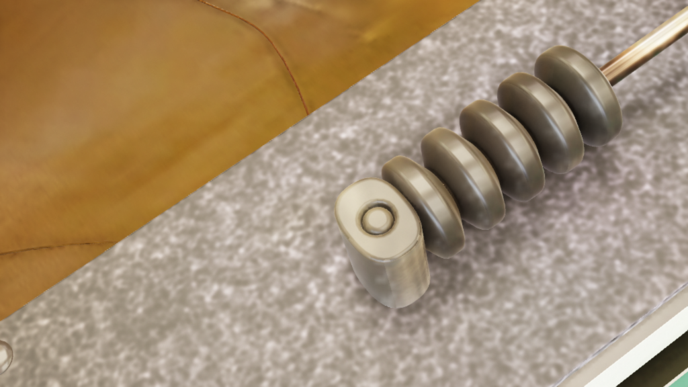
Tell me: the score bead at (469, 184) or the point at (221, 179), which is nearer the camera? The score bead at (469, 184) is nearer the lens.
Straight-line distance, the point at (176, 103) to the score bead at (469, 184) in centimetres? ~118.0 centimeters
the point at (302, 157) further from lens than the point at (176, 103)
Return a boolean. false
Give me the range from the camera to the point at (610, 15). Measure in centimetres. About 29.4 centimeters from the camera.
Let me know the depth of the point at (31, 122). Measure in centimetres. I'd say 140.1 centimeters.
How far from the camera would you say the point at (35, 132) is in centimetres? The point at (35, 132) sits about 139.1 centimeters away.
